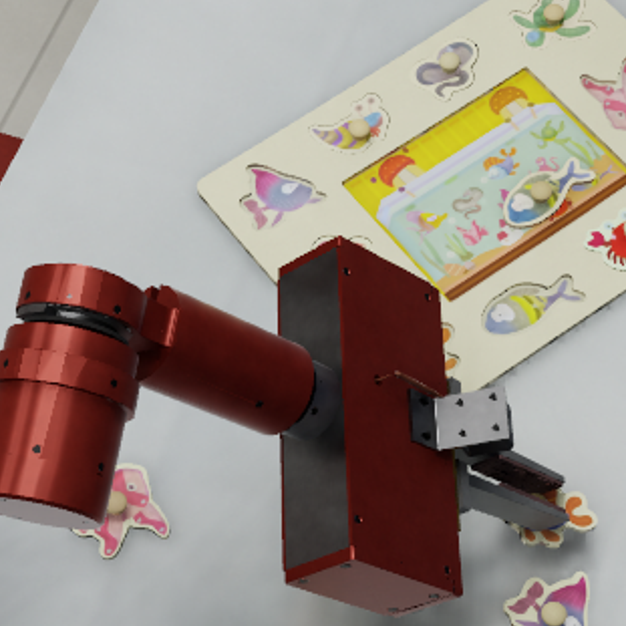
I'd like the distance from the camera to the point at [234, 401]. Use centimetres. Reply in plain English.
64.5 centimetres.
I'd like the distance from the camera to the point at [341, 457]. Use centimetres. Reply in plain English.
66.9 centimetres.
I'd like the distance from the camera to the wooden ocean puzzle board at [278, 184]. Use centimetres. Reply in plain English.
96.4 centimetres.
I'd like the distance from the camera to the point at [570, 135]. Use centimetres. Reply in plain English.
97.3 centimetres.
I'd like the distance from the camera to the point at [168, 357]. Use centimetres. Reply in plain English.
61.7 centimetres.
